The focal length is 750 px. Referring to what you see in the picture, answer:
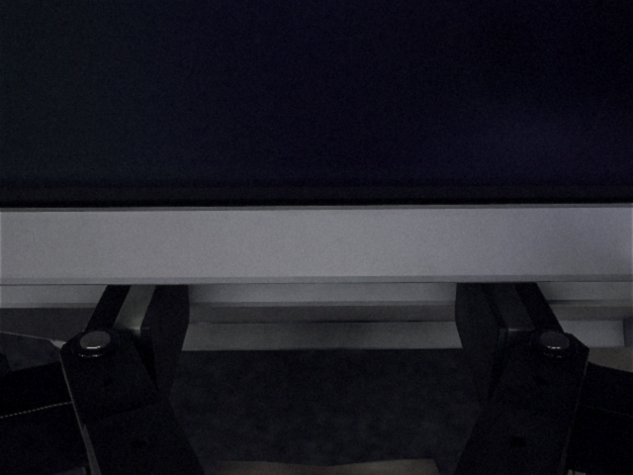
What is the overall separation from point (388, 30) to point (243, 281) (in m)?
0.063

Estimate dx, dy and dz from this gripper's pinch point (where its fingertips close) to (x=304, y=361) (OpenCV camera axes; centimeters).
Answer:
(-1.8, 15.8, 82.3)

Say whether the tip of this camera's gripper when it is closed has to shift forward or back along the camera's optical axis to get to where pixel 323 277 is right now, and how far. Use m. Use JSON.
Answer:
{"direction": "back", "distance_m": 0.039}

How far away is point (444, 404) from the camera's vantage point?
982 mm

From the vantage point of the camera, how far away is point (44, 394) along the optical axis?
0.397 feet

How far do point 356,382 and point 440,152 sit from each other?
86.3 centimetres

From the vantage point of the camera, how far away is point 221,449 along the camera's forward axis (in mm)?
976

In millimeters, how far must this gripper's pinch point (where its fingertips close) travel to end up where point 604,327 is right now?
316

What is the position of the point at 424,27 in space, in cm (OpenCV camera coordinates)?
(2.3, -4.5, 15.8)

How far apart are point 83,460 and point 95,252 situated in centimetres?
3.6

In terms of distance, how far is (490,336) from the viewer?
0.138 meters

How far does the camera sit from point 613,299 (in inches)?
6.88

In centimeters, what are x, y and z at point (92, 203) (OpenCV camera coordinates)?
(-5.1, -0.8, 17.0)

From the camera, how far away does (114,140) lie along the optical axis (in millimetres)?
155

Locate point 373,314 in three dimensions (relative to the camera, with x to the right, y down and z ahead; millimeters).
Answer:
(30, 41, 398)

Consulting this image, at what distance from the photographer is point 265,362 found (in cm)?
99.7

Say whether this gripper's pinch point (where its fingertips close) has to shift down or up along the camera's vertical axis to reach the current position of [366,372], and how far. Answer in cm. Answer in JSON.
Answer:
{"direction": "down", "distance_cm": 17.2}

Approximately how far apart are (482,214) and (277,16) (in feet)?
0.204

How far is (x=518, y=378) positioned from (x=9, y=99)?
11.6 centimetres

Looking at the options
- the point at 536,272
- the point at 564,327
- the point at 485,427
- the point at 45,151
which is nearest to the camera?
the point at 485,427

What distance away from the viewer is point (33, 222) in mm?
137

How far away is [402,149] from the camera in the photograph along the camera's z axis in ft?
0.503

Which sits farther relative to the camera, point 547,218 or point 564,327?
point 564,327

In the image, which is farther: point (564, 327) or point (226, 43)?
point (564, 327)

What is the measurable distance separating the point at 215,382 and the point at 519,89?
0.885 meters

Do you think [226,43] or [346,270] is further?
[226,43]

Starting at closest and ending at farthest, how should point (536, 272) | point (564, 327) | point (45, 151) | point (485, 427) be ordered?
point (485, 427), point (536, 272), point (45, 151), point (564, 327)
